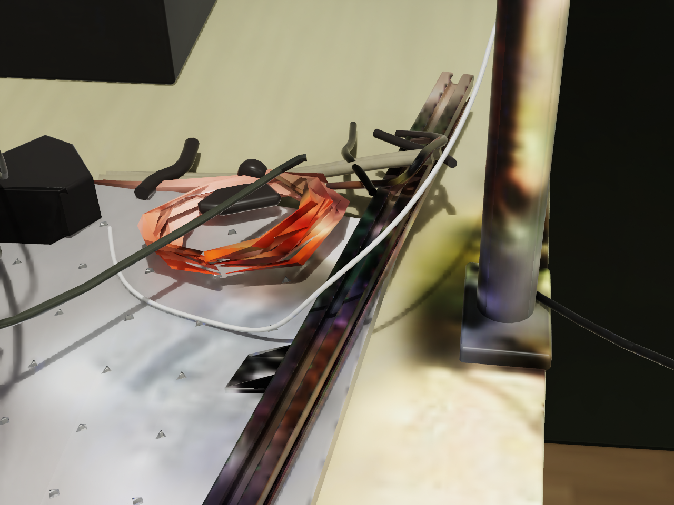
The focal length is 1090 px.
(1) Check the photo: how much farther is the spot at pixel (566, 499) than the spot at pixel (478, 490)?
Solution: Approx. 104.3 cm
(2) is the spot at pixel (562, 44) closer than 27 cm to the camera
Write 1 for yes and 0 for no.
Solution: 0
(3) How far apart are the spot at pixel (478, 490) and the spot at pixel (562, 44) in real space, point to point?
Solution: Approx. 20.9 cm
(4) For this photo, is the spot at pixel (508, 312) or the spot at pixel (179, 151) closer to the camera?
Solution: The spot at pixel (508, 312)
(5) Estimate depth: the spot at pixel (343, 468).
Solution: Approx. 52.4 cm
(6) Is the spot at pixel (575, 498) more than 100 cm from where the picture was taken? Write 1 for yes and 0 for no.
Solution: 1
